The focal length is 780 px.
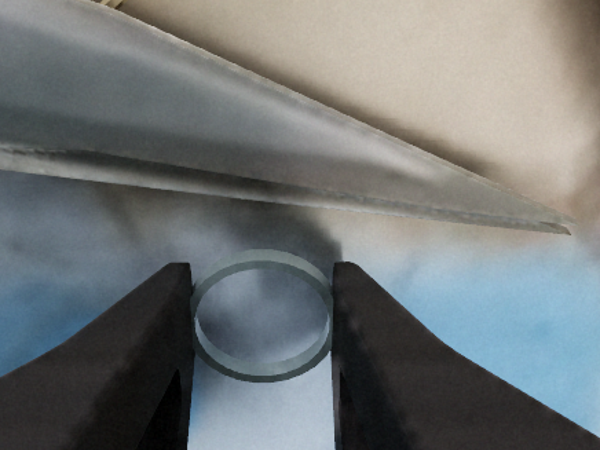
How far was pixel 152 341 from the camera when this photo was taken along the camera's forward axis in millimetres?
76

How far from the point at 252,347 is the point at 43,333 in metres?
0.030

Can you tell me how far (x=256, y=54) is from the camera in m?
0.092

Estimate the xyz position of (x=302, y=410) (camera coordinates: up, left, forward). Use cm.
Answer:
(-2.8, 0.0, 12.2)

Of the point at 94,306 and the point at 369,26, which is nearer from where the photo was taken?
the point at 369,26

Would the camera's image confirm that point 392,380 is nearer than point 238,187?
Yes

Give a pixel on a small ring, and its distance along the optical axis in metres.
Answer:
(293, 368), 0.110 metres

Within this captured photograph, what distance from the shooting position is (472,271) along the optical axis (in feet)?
0.358

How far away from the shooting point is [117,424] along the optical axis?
0.064 metres

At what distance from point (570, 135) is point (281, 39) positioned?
0.127 ft

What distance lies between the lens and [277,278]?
0.109 metres

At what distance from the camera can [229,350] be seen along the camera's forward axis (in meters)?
0.115

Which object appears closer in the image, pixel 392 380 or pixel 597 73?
pixel 392 380

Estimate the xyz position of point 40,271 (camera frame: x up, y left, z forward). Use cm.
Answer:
(-0.6, 3.6, 10.7)

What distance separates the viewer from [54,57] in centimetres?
8.2

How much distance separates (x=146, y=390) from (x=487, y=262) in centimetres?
5.3

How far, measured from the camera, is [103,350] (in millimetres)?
69
